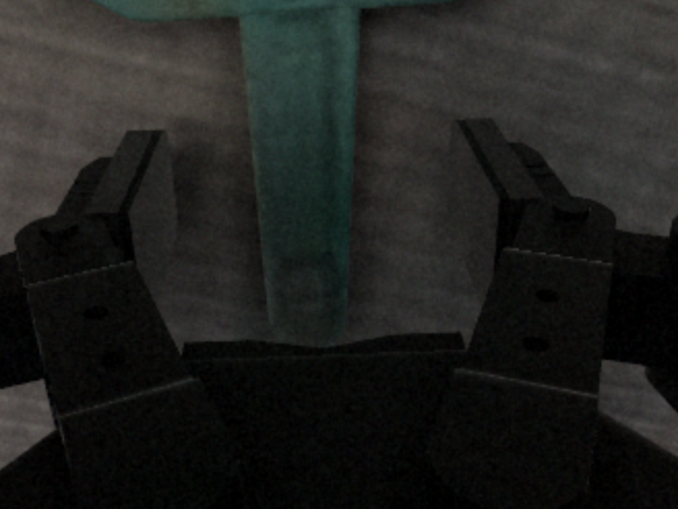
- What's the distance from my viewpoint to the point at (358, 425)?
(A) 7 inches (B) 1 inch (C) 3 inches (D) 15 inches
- C
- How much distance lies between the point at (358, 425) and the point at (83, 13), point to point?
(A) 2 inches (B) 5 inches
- B
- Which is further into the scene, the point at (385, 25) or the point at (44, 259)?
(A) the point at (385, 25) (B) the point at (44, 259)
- A
